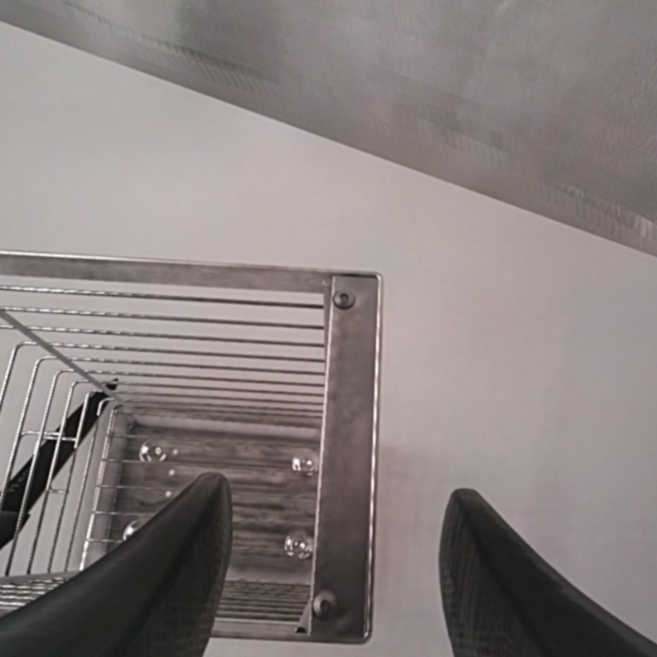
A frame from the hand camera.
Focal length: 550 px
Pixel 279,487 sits 346mm from the camera.
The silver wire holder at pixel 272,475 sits 348mm from the camera.
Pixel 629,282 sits 424mm from the camera.
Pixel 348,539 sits 133mm from the camera.
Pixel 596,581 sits 339mm from the camera.
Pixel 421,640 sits 320mm from the camera.
